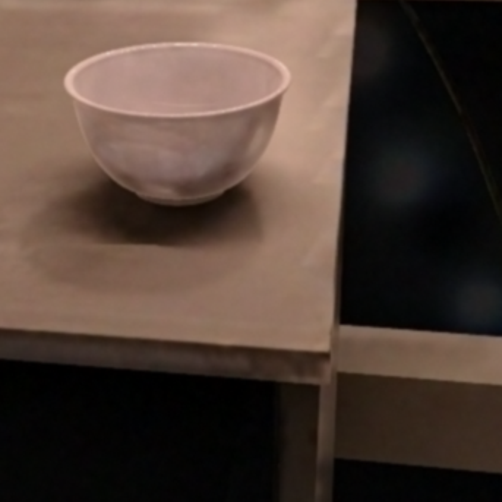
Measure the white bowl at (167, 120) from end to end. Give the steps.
Real size: about 10.7 cm
Endpoints: (79, 124), (275, 124)
Size in the image = 275 - 79 = 196 px
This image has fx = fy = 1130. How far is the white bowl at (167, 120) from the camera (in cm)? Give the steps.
Depth = focal length * real size / size in the image = 1130 * 10.7 / 196 = 61.7 cm
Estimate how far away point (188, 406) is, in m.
0.889
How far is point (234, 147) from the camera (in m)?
0.604
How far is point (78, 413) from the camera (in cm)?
88.4
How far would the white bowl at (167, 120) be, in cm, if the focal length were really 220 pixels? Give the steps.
Depth = focal length * real size / size in the image = 220 * 10.7 / 196 = 12.0 cm
